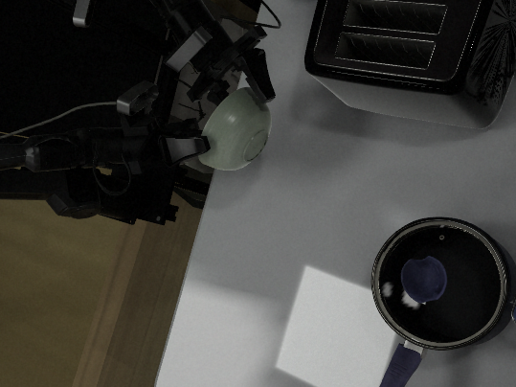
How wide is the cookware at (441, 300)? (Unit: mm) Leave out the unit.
166
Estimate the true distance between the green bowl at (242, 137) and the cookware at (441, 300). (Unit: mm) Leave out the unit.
331
